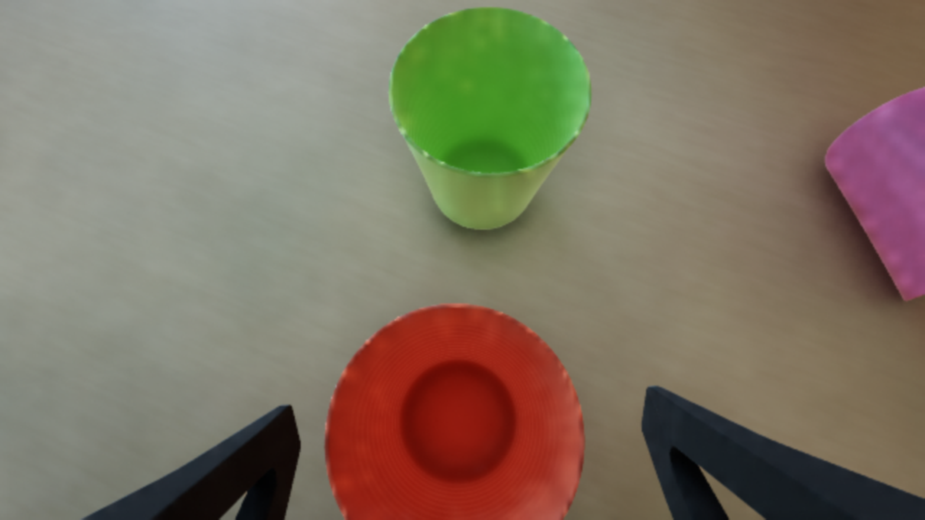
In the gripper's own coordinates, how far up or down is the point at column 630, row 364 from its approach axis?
Down by 52 millimeters
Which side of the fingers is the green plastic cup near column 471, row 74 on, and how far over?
Right by 6 millimeters
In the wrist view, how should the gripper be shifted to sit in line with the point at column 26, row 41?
Left by 277 millimeters and up by 103 millimeters
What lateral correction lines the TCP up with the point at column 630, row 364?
Right by 85 millimeters
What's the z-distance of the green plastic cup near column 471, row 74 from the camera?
207 millimeters
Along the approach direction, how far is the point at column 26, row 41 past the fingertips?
232 millimeters
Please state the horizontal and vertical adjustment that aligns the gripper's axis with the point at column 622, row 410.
Right by 78 millimeters and down by 69 millimeters
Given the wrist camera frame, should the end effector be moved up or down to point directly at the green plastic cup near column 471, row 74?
Up
